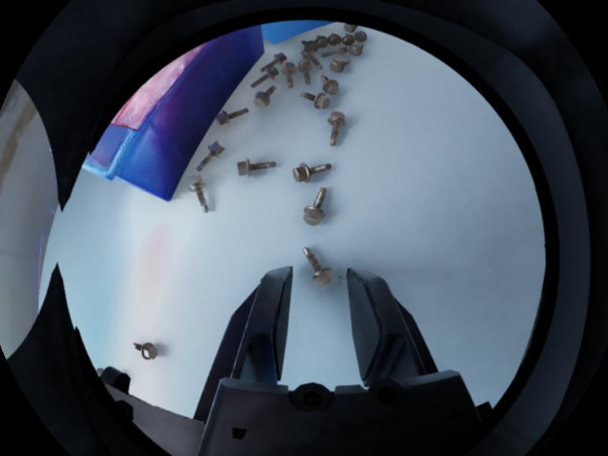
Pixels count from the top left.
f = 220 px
How far is the point at (237, 419) located from the screw at (327, 279) (centimetres)? Roughly is fine.
Answer:
8 centimetres
How far is the point at (261, 300) located from the point at (200, 181) (centimetres)? Roughly is fine.
Answer:
8 centimetres
How far is the point at (116, 143) located from the point at (216, 65) (centimetres)? Roughly is fine.
Answer:
10 centimetres
How far is the point at (158, 157) located from the point at (270, 294) (centimetres)? Roughly is fine.
Answer:
9 centimetres
How far back from the lens is the screw at (327, 279) (centimetres)? Roughly is fine.
Answer:
10 centimetres
How big is the depth gap between the point at (158, 157) and the point at (270, 294) (centimetres)? Roughly is fine.
Answer:
3 centimetres
